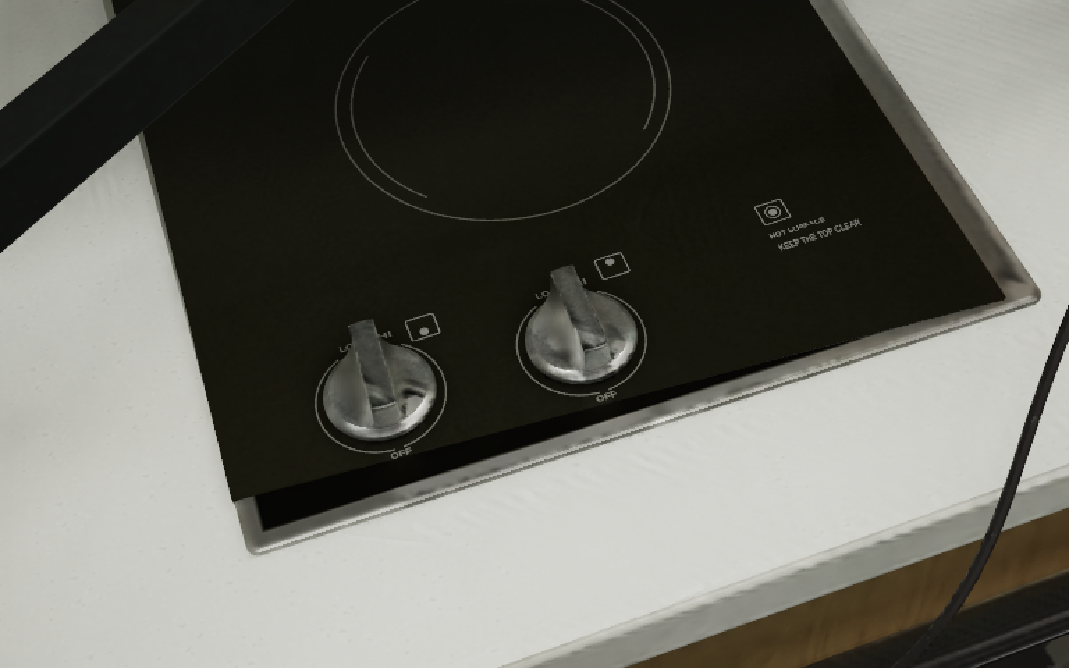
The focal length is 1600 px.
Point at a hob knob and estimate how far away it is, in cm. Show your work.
Location: (597, 337)
Opposite edges: (541, 305), (620, 370)
Size in pixels = √((620 − 541)² + (370 − 305)²) = 102 px
Physical size ≈ 4.0 cm
Depth = focal length × physical size / size in pixels = 1600 × 4.0 / 102 = 62.7 cm
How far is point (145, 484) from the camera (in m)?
0.579
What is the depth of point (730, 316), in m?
0.599
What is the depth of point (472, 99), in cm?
67.5
